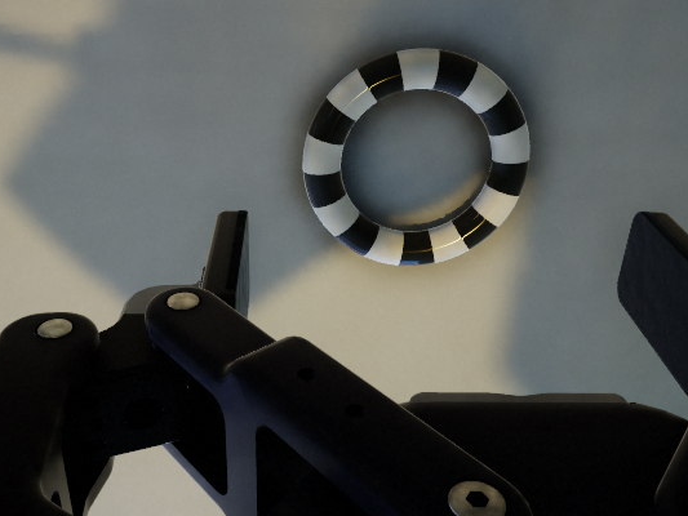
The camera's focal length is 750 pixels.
<question>Can you tell how far the spot at [208, 163] is from the camera? Reply in plain English.</question>
<answer>The camera is separated from the spot at [208, 163] by 20.4 cm.</answer>
<question>What's the depth of the striped ring at [476, 217] in this frame? Reply in plain English.</question>
<answer>In this image, the depth of the striped ring at [476, 217] is roughly 20.8 cm.</answer>
<question>quick q: the spot at [404, 19] under 50 cm from the cam?</question>
<answer>yes</answer>
